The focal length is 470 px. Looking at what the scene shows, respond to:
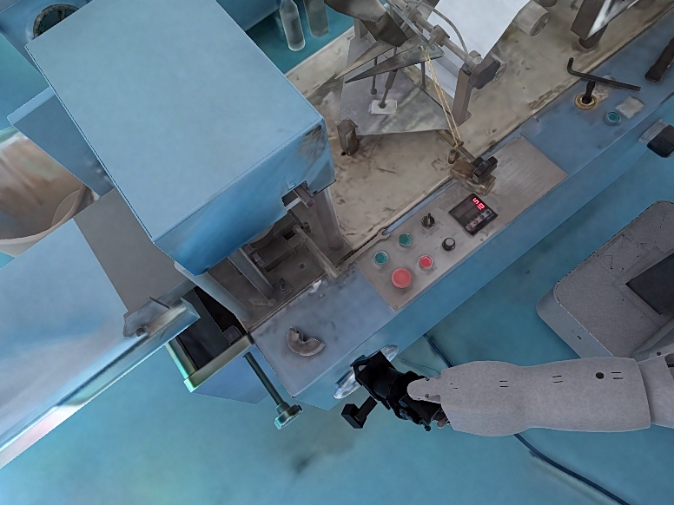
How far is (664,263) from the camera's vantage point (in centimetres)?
125.1

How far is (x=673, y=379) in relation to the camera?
0.658 m

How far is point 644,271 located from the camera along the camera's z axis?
53.88 inches

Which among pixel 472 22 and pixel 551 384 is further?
pixel 472 22

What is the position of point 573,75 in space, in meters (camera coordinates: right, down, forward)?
(0.547, -0.410, 1.125)

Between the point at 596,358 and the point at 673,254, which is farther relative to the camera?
the point at 673,254

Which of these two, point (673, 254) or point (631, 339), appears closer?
point (673, 254)

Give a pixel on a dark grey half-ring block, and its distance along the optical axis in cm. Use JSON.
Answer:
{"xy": [292, 340], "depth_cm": 95.1}

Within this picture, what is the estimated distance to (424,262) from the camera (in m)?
1.000

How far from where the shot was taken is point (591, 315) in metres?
1.421

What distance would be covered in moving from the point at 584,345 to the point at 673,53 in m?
0.828

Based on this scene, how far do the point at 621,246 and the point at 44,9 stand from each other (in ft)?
6.293

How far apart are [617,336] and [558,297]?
0.186 meters

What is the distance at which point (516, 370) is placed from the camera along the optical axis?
743 mm

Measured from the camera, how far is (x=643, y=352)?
1.303m

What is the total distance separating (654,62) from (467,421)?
937mm

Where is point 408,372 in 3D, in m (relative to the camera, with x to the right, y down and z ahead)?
(0.130, 0.220, 0.866)

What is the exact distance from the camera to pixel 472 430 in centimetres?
77.3
